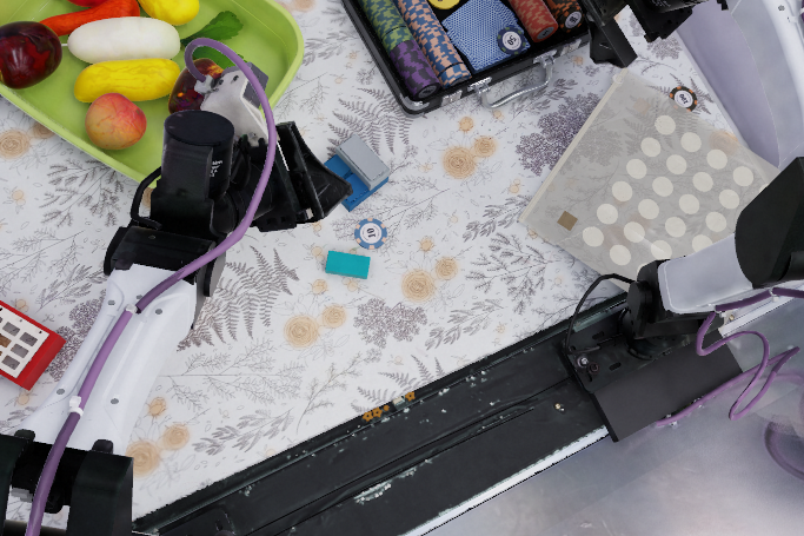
A grasp on the blue playing cards seen at (462, 26) requires a jaw opening of about 2.2 in.
